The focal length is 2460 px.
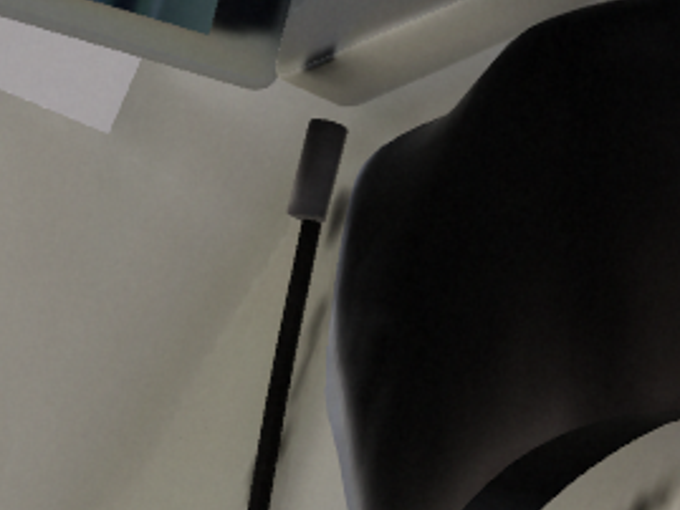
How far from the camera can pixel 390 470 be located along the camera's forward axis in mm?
453

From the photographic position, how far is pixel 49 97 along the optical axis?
0.684m

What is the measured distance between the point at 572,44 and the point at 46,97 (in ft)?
0.930

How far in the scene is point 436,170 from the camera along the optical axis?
448 mm

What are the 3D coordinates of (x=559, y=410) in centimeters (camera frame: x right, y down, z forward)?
(3.8, 2.7, 42.3)

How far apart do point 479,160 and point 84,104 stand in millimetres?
270

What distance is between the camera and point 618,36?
1.391 feet

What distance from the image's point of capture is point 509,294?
16.96 inches

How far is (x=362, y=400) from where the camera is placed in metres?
0.461

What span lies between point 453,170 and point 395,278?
25 millimetres

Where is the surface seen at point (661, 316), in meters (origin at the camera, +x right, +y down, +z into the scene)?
(0.054, 0.010, 0.412)

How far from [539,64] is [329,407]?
8.3 cm

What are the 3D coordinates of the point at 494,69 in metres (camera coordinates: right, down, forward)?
(0.027, -0.033, 0.438)

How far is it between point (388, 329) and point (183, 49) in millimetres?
126

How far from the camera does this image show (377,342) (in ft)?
1.501

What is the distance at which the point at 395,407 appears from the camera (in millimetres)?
452

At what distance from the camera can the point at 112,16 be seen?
554mm
